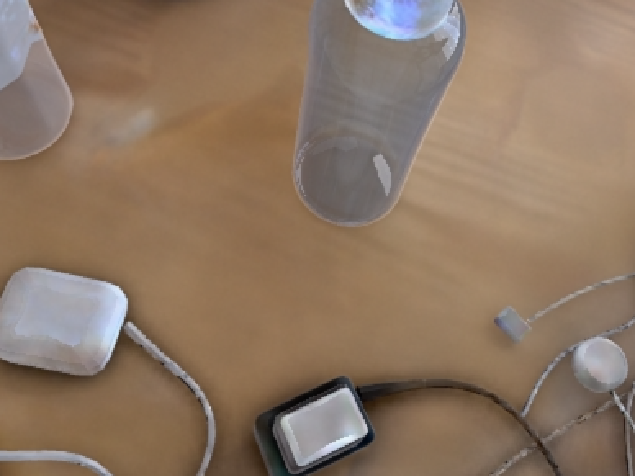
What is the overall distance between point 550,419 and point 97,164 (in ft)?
0.924

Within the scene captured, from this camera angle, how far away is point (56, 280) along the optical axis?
35.5cm

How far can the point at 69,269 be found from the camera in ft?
1.233

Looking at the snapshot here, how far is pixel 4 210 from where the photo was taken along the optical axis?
385mm

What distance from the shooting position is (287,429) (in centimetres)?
30.1

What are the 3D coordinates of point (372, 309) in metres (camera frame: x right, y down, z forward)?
(0.030, 0.038, 0.380)

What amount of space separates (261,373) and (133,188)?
125 millimetres

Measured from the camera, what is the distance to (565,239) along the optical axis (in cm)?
40.4

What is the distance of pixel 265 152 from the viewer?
1.345 feet

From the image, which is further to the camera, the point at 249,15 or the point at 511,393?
the point at 249,15

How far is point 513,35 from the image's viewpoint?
18.10 inches

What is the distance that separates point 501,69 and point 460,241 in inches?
5.16

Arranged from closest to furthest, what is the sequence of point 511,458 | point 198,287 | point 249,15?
point 511,458 < point 198,287 < point 249,15

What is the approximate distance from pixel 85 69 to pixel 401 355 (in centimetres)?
25.1

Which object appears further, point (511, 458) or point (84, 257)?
point (84, 257)

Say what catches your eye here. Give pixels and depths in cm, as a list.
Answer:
- white earbud case (49, 318): 34.7 cm
- clear bottle (365, 141): 30.8 cm

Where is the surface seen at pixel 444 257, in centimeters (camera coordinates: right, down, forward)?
(7.3, 1.1, 39.4)

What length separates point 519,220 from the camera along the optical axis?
0.407 m
